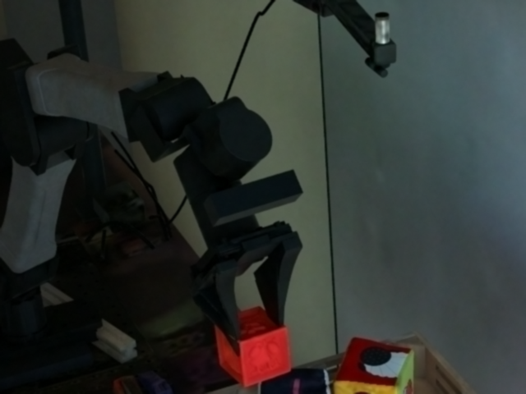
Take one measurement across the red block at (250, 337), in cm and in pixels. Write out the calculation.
True span ≈ 7.7 cm
Opposite edges: (241, 311), (265, 379)
Apparent span = √((265 - 241)² + (379 - 311)²) = 72 px
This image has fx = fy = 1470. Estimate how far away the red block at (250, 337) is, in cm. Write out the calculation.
Distance = focal length × true span / apparent span = 1470 × 7.7 / 72 = 157.2 cm
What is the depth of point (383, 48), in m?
1.669
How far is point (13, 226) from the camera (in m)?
1.813
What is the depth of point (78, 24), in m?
2.182
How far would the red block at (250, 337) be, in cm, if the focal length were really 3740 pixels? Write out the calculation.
Distance = focal length × true span / apparent span = 3740 × 7.7 / 72 = 400.0 cm
